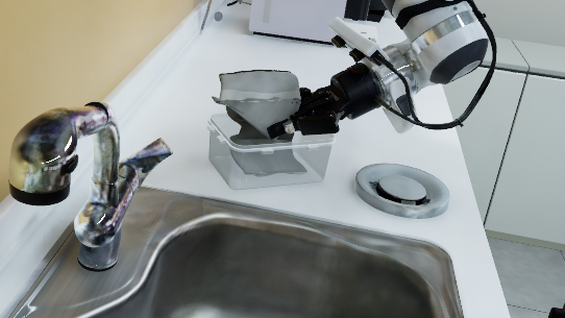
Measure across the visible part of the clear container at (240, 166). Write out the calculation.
Physical span ≈ 18.6 cm
Edges: (209, 147), (326, 170)
Span in the image = sqrt((326 - 209)^2 + (170 - 147)^2) = 119 px
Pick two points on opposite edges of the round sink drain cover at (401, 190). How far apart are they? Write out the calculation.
Physical span ≈ 14.1 cm
Edges: (355, 181), (449, 200)
Span in the image = sqrt((449 - 355)^2 + (200 - 181)^2) = 96 px
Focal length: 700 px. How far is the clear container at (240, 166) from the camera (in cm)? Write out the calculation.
Distance = focal length * physical span / span in the image = 700 * 18.6 / 119 = 109.4 cm
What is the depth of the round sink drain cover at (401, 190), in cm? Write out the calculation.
Distance = focal length * physical span / span in the image = 700 * 14.1 / 96 = 102.8 cm
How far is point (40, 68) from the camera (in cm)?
89.6
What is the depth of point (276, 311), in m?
1.038
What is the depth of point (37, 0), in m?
0.852
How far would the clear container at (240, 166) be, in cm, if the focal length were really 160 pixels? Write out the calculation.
Distance = focal length * physical span / span in the image = 160 * 18.6 / 119 = 25.0 cm
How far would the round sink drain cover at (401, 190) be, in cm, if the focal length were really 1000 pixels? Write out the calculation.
Distance = focal length * physical span / span in the image = 1000 * 14.1 / 96 = 146.9 cm
